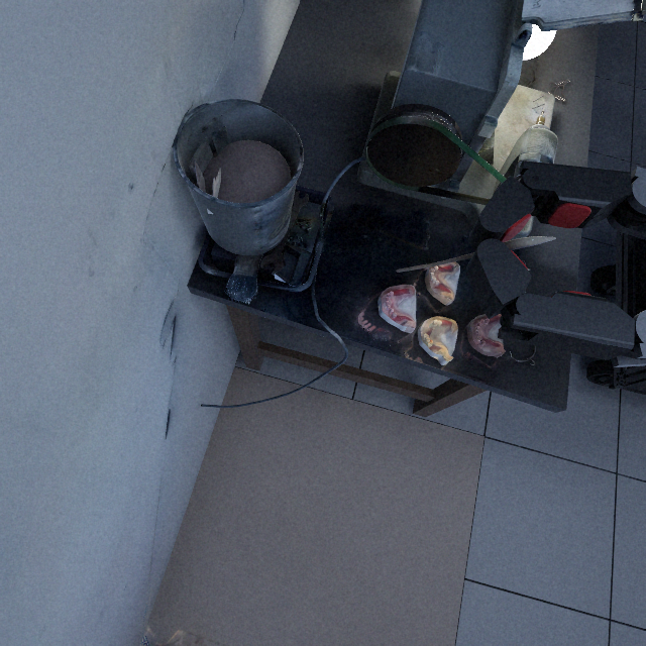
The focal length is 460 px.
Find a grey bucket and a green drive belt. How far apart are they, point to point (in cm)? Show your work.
Grey bucket: at (252, 206), depth ~ 54.8 cm
Green drive belt: at (453, 139), depth ~ 62.1 cm
Difference in the image plane ~ 28.0 cm
Depth difference = 62.1 - 54.8 = 7.3 cm
Distance = sqrt(difference in the image plane**2 + depth difference**2) = sqrt(28.0**2 + 7.3**2) = 28.9 cm
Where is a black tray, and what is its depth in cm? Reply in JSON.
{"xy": [327, 212], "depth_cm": 77.9}
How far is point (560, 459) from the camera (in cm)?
141.7
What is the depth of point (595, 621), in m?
1.281
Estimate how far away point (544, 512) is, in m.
1.363
